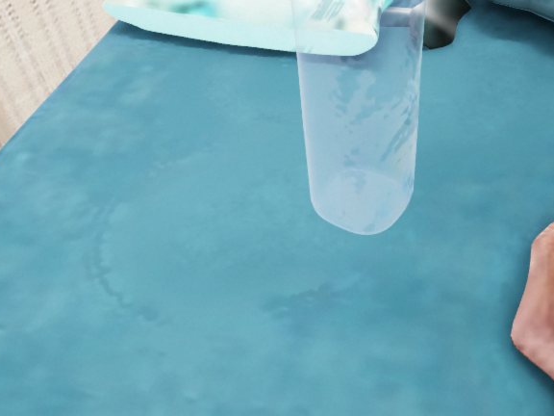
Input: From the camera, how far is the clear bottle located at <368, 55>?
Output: approx. 0.24 m
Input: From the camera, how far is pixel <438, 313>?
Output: approx. 0.29 m
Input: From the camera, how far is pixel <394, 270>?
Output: approx. 0.31 m
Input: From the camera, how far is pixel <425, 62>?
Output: approx. 0.42 m
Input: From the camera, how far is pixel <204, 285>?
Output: approx. 0.31 m
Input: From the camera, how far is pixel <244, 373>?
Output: approx. 0.28 m
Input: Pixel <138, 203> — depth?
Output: approx. 0.36 m
